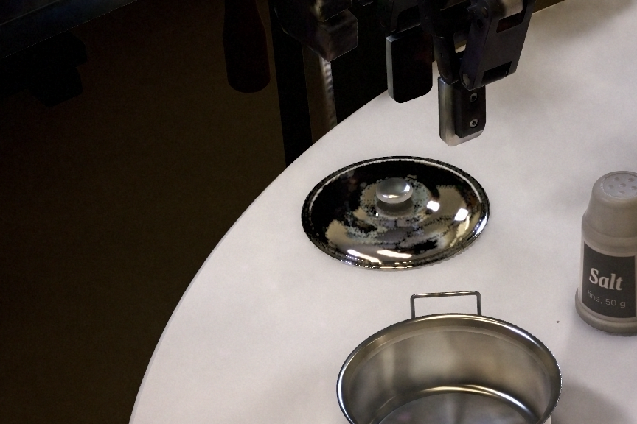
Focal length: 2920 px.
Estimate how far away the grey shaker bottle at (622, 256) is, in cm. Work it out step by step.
True span ≈ 7.8 cm
Endpoints: (622, 170), (622, 334)
Apparent span = 334 - 170 = 164 px
Depth = focal length × true span / apparent span = 2920 × 7.8 / 164 = 138.9 cm
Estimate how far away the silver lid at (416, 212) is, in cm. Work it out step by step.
True span ≈ 9.4 cm
Endpoints: (301, 212), (489, 212)
Apparent span = 489 - 301 = 188 px
Depth = focal length × true span / apparent span = 2920 × 9.4 / 188 = 146.0 cm
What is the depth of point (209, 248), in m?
2.670
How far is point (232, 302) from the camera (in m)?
1.415
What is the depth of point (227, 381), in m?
1.367
